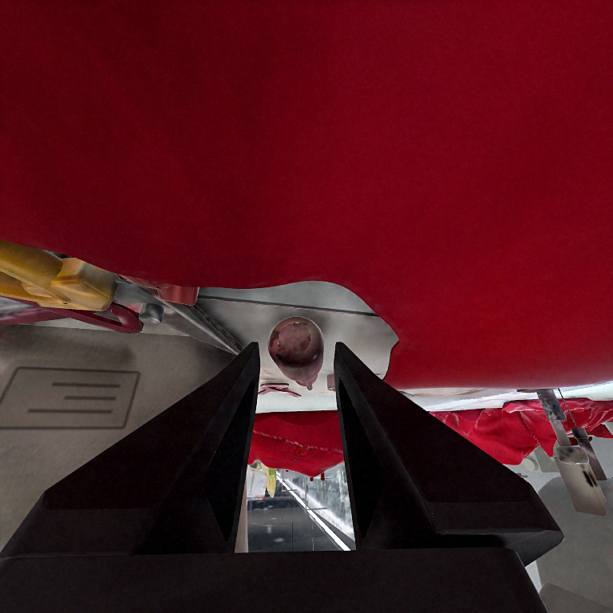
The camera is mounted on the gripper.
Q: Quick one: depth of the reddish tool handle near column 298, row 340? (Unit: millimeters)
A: 95 millimetres, roughly.
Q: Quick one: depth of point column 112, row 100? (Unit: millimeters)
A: 32 millimetres, roughly.
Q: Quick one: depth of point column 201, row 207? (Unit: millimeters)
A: 46 millimetres, roughly.
